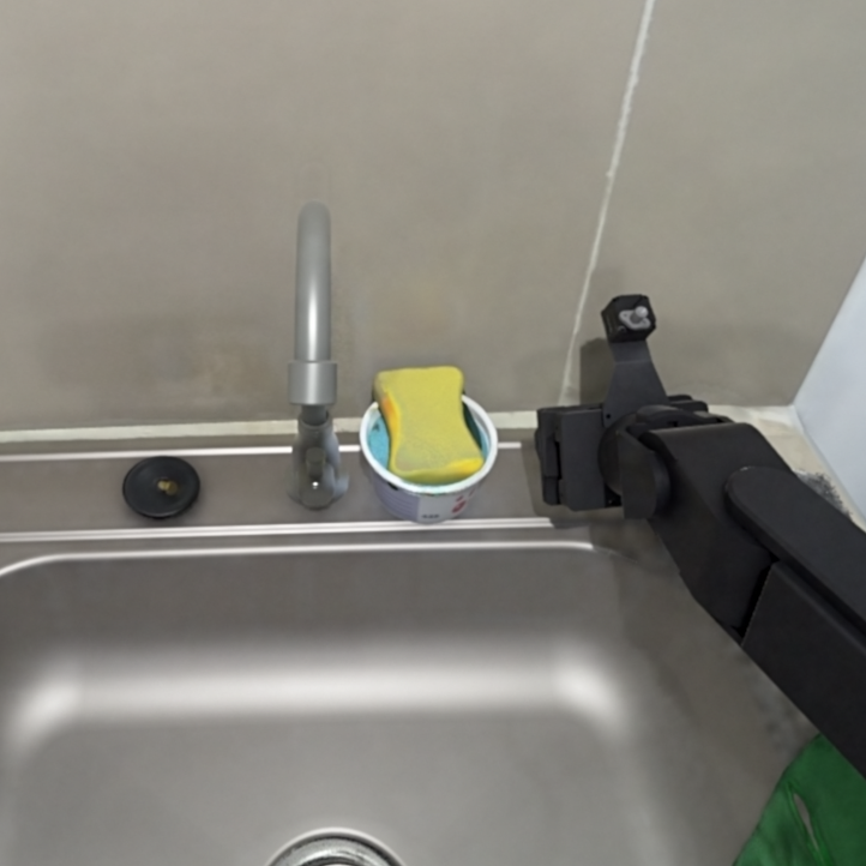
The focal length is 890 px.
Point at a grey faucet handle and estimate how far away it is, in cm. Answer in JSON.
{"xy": [311, 483], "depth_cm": 63.1}
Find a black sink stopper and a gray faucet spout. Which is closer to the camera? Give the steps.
Black sink stopper: pixel (180, 488), depth ≈ 66.9 cm
Gray faucet spout: pixel (318, 379), depth ≈ 42.2 cm
Comparison: 42.2 < 66.9
Closer to the camera: gray faucet spout
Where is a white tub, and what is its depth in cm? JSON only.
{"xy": [440, 500], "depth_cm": 62.8}
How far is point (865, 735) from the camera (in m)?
0.384
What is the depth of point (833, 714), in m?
0.398
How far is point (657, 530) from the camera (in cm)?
50.7
